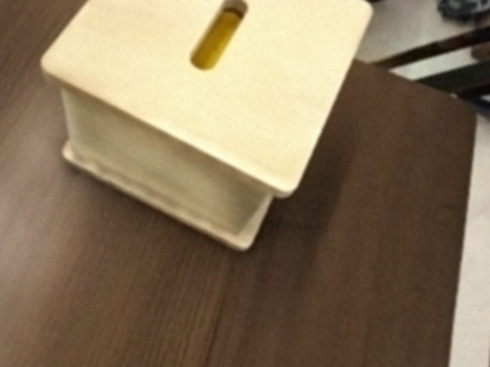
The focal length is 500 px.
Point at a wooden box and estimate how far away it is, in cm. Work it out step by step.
Pixel: (235, 108)
Endpoints: (76, 13), (319, 135)
Apparent size = √((319 - 76)² + (135 - 13)²) = 272 px
Actual size ≈ 15.0 cm
Depth = focal length × actual size / apparent size = 500 × 15.0 / 272 = 27.6 cm
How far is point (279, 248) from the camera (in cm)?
36.0
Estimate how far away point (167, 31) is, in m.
0.282
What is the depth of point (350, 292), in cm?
35.6
